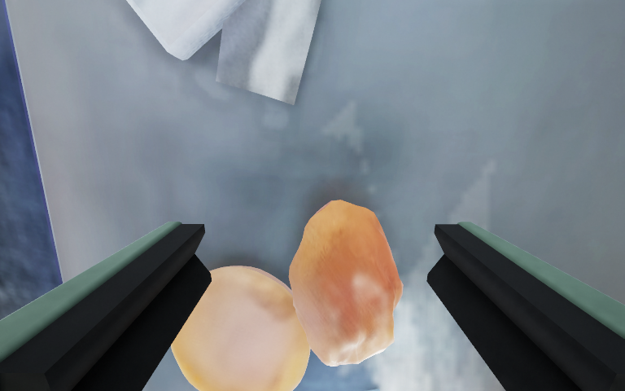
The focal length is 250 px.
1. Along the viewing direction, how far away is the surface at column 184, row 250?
0.067 metres
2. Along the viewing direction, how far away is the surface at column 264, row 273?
0.143 metres
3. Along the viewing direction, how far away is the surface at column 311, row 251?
0.117 metres
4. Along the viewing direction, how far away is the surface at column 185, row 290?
0.071 metres
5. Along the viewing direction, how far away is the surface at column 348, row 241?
0.112 metres
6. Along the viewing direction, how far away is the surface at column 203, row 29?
0.105 metres
